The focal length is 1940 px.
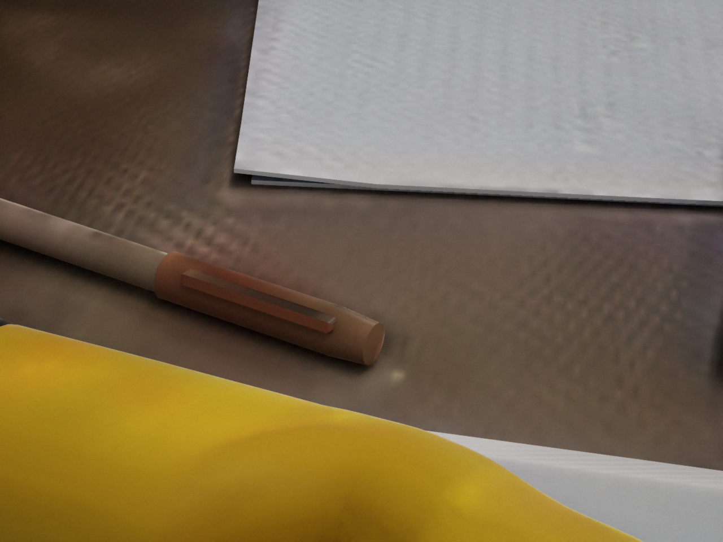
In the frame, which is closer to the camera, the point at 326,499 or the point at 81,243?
the point at 326,499

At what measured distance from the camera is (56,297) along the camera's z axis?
0.411m

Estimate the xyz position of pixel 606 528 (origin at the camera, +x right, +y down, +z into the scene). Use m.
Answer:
(0.034, 0.036, 0.273)

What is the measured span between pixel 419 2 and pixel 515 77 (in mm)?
59

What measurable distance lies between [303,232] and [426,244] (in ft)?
0.093

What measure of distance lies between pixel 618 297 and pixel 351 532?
0.160m

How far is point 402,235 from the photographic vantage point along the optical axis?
0.447 meters

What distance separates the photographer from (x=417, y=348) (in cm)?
40.3

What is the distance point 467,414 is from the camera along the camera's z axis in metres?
0.381

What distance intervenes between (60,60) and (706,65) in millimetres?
179

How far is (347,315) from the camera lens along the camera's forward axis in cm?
39.1

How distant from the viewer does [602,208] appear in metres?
0.467

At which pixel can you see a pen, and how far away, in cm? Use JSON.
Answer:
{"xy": [37, 235], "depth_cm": 42.0}

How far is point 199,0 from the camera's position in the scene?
572 millimetres

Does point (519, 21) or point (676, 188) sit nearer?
point (676, 188)

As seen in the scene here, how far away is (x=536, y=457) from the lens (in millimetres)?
357

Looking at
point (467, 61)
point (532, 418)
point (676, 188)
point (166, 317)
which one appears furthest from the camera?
point (467, 61)

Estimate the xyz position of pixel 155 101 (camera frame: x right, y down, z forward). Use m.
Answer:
(-0.053, -0.044, 0.505)
